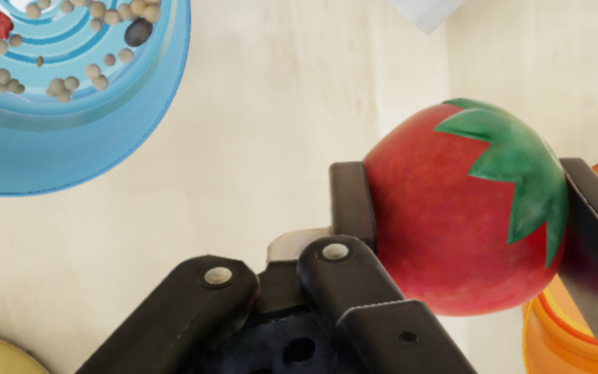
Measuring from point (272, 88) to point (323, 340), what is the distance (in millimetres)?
164

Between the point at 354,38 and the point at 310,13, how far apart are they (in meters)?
0.018

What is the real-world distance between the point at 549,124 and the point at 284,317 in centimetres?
19.1

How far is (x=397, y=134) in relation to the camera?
15.5 cm

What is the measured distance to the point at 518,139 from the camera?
0.144 m

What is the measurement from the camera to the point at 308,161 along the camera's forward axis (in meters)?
0.285

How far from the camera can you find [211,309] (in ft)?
0.356

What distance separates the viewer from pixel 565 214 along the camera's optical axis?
147mm

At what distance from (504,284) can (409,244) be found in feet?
0.063

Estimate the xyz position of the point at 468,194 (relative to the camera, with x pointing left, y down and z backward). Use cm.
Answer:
(-3.1, 0.1, -13.9)

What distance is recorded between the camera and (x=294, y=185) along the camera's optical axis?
0.948 ft

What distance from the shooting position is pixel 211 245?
0.986ft

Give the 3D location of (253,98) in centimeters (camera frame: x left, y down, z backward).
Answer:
(1.7, -3.2, -27.4)

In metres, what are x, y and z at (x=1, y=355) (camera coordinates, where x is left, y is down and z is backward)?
(0.120, 0.068, -0.310)

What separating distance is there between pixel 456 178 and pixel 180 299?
5.8 centimetres

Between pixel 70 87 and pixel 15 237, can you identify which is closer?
pixel 70 87

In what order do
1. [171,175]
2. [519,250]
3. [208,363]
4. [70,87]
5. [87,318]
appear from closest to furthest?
[208,363], [519,250], [70,87], [171,175], [87,318]

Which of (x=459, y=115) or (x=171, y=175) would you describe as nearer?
(x=459, y=115)

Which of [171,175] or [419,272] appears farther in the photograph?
[171,175]

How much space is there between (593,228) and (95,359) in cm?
8.9

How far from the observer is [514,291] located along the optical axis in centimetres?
14.5

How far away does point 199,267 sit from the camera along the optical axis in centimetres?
11.8

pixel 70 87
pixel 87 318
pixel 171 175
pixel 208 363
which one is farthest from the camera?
pixel 87 318
